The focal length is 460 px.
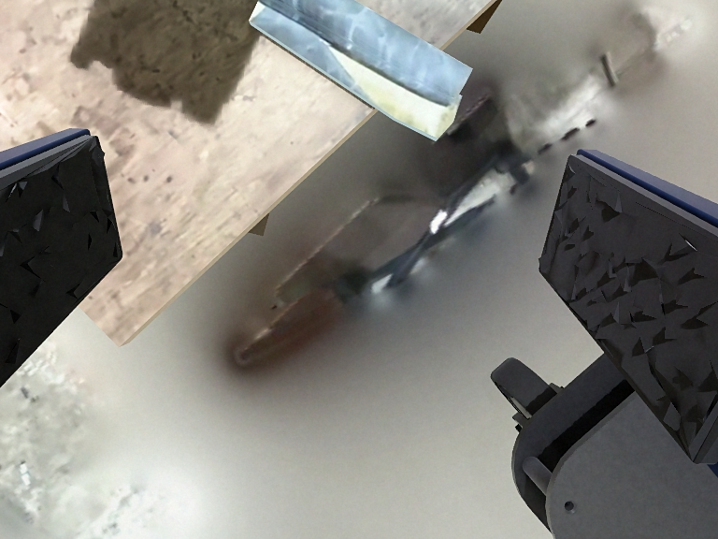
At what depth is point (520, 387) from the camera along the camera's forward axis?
0.639m

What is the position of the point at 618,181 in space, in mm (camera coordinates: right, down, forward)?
(41, -14, 73)

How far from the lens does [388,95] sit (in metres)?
0.288

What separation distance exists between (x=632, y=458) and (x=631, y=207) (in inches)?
17.87

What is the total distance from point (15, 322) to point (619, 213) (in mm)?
90

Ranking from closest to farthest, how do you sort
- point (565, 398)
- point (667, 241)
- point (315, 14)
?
1. point (667, 241)
2. point (315, 14)
3. point (565, 398)

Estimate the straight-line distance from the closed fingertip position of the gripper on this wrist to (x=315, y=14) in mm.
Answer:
230

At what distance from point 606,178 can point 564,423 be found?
505mm

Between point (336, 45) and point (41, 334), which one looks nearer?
point (41, 334)

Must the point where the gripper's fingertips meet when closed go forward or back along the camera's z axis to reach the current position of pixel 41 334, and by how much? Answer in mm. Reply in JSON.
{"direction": "back", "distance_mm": 24}

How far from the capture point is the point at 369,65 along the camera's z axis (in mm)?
287

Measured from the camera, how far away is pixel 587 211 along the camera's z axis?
8.1cm

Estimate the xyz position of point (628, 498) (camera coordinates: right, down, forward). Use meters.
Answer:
(0.248, 0.211, 0.428)

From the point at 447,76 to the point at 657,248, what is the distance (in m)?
0.240

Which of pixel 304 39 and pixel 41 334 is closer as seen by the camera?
pixel 41 334

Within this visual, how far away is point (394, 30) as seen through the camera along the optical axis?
0.882 ft

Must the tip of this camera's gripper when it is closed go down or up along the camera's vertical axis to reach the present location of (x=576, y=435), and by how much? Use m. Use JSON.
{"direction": "down", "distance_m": 0.195}

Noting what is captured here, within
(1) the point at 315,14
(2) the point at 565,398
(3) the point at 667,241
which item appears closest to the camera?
(3) the point at 667,241

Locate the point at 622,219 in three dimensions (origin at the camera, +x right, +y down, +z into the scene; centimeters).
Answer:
(4.0, -0.8, 7.1)

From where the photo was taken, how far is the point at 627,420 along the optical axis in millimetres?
426

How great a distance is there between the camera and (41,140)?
0.243 ft

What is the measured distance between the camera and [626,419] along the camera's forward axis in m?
0.426

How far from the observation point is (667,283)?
0.201 feet

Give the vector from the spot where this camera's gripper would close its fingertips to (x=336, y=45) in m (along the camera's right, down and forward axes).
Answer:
(-0.010, -0.127, 0.194)

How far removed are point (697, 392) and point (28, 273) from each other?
0.090 metres

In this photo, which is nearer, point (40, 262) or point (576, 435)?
point (40, 262)

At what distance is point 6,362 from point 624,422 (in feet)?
1.585
